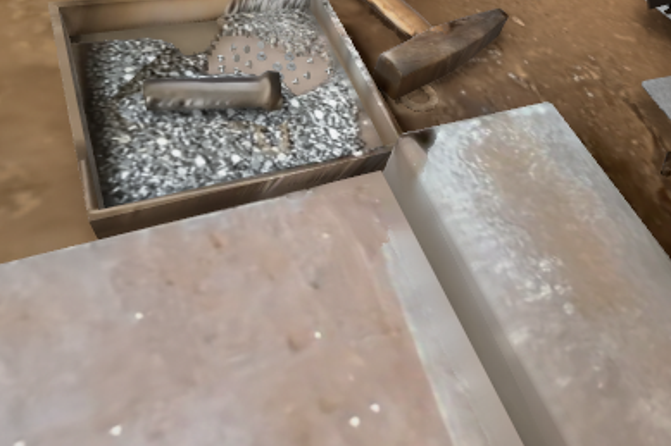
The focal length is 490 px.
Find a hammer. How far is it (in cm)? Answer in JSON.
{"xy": [444, 55], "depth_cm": 35.4}
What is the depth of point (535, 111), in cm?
30.8
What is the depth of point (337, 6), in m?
0.404
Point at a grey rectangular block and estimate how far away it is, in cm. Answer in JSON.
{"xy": [563, 297], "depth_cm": 24.0}
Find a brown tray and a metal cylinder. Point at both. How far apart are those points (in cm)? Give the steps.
Brown tray: pixel (116, 16), depth ≈ 32.8 cm
Metal cylinder: pixel (233, 90), depth ≈ 29.7 cm
Difference across the image ≈ 10.3 cm
Depth difference = 32.8 − 29.7 = 3.1 cm
Straight-line distance = √(difference across the image² + depth difference²) = √(10.3² + 3.1²) = 10.8 cm
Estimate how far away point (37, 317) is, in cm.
21.9
